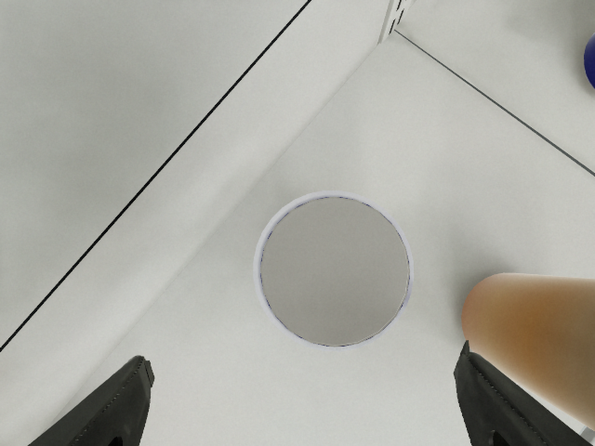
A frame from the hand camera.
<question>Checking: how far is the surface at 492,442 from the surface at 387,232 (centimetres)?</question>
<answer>Roughly 6.6 centimetres.</answer>
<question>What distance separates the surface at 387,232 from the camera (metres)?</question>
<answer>The surface at 387,232 sits about 0.120 metres away.</answer>
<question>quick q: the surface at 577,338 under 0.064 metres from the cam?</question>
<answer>no</answer>
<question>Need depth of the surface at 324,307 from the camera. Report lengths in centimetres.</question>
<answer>Looks like 11.9 centimetres.</answer>
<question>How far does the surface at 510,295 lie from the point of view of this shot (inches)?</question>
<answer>About 7.1 inches from the camera.</answer>
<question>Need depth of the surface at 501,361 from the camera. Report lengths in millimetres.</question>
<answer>About 178 millimetres from the camera.</answer>
